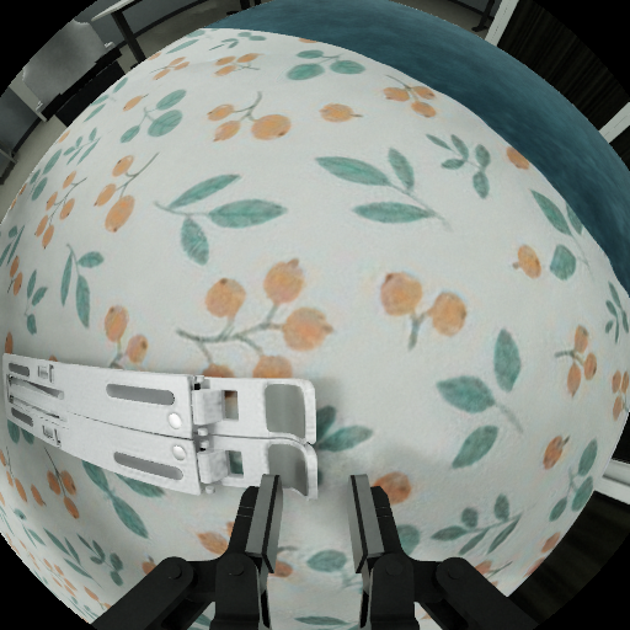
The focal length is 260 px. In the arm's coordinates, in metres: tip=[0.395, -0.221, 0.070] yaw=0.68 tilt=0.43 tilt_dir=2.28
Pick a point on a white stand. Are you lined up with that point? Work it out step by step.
White stand: at (142, 422)
Going straight down, the gripper lands at: (315, 488)
Offset right in the picture ≈ -0.086 m
Offset up in the picture ≈ 0.023 m
Picture right, in the arm's axes = (cos(yaw), sin(yaw)) = (cos(0.68), sin(0.68)) = (0.778, 0.629)
Picture up, in the arm's axes = (-sin(yaw), cos(yaw)) = (-0.629, 0.778)
Move = offset right × picture right + offset up × picture up = -0.086 × (0.778, 0.629) + 0.023 × (-0.629, 0.778) = (-0.081, -0.036) m
Goal = tip + move = (0.395, -0.221) + (-0.081, -0.036) = (0.314, -0.257) m
Distance to move = √((-0.081)² + (-0.036)²) = 0.089 m
Lined up (within 0.02 m)? 0.089 ≥ 0.02, so no
